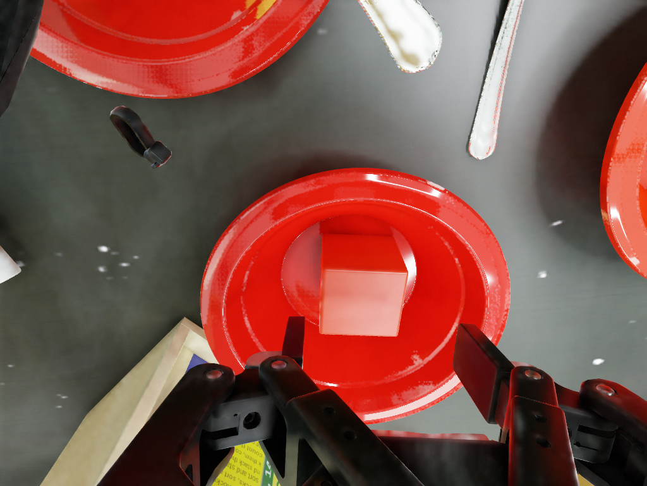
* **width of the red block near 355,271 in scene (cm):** 4.8
